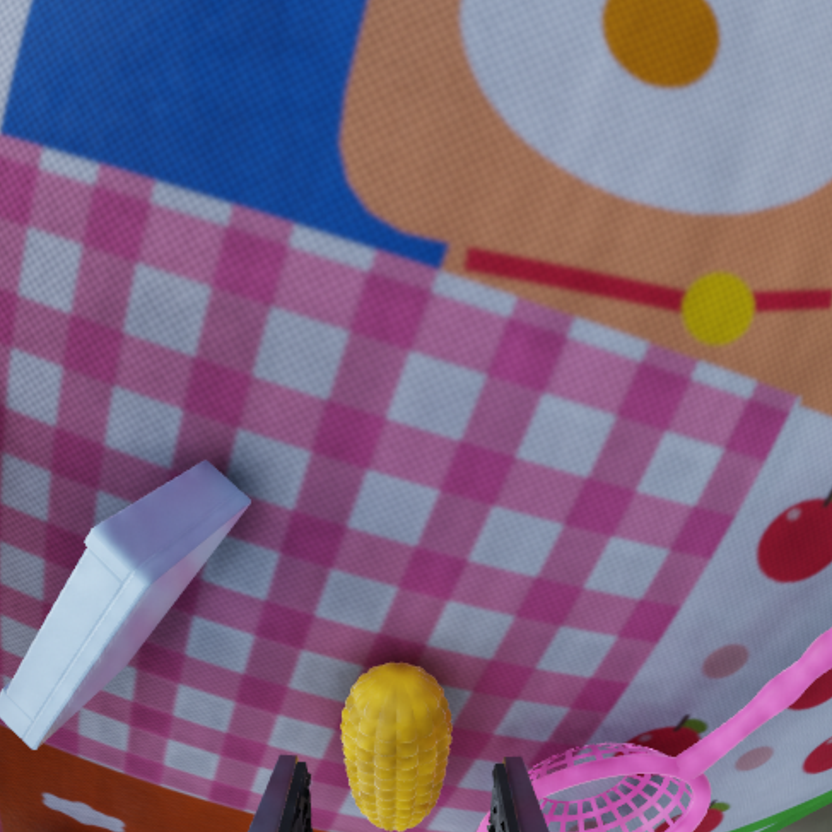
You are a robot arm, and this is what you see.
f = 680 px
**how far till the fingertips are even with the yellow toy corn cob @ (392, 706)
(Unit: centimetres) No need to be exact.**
2 centimetres

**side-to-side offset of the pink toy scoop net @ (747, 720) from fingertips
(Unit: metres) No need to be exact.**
0.09 metres right

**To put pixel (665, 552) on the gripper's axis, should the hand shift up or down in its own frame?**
Up

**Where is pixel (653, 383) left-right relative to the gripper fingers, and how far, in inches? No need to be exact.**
2 inches right

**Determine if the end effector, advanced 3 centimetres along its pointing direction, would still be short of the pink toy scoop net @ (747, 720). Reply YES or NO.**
NO

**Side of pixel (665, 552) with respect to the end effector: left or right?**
Right

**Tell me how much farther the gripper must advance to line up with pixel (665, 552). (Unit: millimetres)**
26 millimetres

